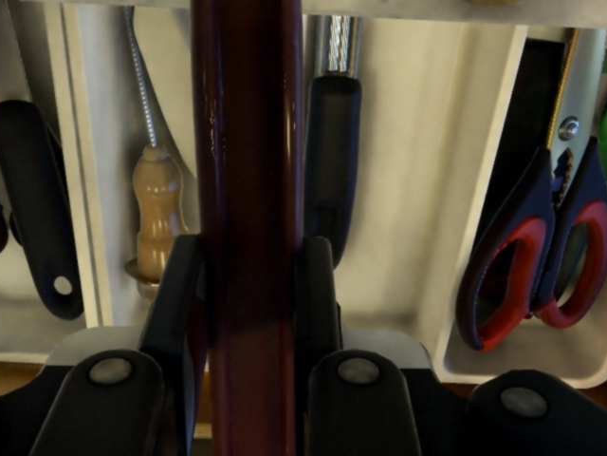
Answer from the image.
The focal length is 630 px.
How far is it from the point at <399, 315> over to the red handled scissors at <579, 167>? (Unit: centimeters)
About 13.7 cm apart.
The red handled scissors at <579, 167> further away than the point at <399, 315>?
No.
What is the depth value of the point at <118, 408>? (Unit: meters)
I'd estimate 0.070 m.
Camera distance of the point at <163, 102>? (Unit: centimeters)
About 30.1 cm.
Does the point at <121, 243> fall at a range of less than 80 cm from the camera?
Yes.
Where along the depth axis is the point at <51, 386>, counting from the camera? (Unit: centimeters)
Estimated at 8.0 cm.
